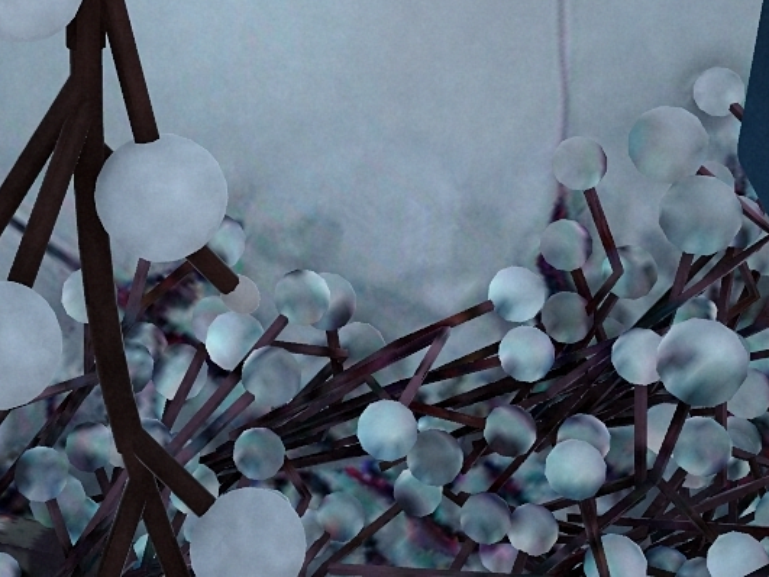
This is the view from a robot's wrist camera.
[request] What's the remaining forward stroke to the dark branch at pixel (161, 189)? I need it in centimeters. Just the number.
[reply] 3
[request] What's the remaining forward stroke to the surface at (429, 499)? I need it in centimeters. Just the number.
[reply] 19
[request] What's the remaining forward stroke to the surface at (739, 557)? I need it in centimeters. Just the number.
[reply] 13
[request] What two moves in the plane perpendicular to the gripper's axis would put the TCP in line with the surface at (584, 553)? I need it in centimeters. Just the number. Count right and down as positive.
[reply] [6, 18]
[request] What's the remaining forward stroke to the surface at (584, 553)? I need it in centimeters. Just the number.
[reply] 16
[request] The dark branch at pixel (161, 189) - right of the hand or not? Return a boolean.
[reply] False
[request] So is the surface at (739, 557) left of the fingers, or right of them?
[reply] right
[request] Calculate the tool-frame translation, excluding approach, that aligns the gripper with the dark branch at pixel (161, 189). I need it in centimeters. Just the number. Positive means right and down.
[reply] [-1, 3]
